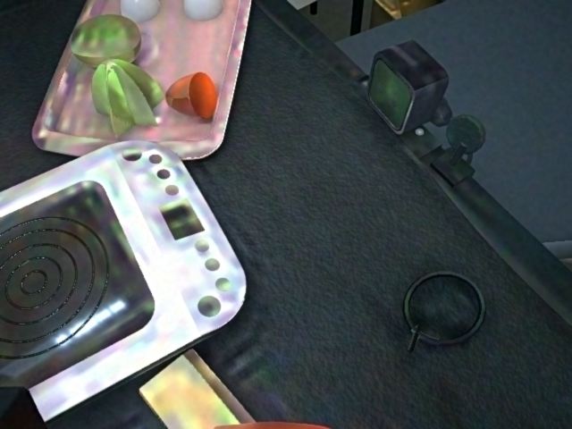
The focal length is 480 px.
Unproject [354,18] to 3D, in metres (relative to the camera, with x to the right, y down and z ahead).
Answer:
(0.151, -0.433, 1.069)

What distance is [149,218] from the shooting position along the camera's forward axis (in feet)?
1.006

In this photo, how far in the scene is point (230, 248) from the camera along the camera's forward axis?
305 mm

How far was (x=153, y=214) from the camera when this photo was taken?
0.309 metres

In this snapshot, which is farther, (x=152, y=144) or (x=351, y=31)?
(x=351, y=31)

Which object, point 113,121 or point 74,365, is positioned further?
point 113,121

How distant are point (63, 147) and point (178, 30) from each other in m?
0.151

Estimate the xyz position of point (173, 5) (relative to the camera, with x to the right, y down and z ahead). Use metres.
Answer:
(-0.104, -0.194, 0.451)

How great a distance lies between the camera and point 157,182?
12.79 inches

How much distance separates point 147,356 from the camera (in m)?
0.263

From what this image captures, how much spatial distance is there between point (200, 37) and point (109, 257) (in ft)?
0.757

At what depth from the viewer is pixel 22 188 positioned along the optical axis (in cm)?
32.1

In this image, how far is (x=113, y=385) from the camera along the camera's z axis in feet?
0.852

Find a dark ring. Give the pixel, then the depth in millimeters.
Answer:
(468,281), 307 millimeters

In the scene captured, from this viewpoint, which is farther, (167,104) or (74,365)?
(167,104)

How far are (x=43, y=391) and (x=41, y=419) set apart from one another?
0.774ft

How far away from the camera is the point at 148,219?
1.004 ft

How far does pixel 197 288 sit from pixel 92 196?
0.319ft
